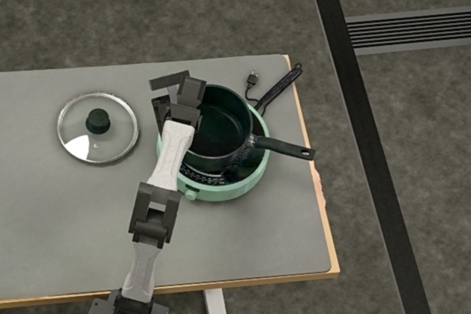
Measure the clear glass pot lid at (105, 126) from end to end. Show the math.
Physical size ≈ 19.8 cm
Endpoints: (57, 126), (138, 126)
Size in pixels = 138 - 57 = 81 px
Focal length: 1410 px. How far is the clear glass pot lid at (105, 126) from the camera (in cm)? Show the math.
Distance = focal length × physical size / size in pixels = 1410 × 19.8 / 81 = 344.7 cm
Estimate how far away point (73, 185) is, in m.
3.368
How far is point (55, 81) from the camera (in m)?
3.484
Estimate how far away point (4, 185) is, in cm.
335.2
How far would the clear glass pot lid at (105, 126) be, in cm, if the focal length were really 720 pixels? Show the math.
Distance = focal length × physical size / size in pixels = 720 × 19.8 / 81 = 176.0 cm
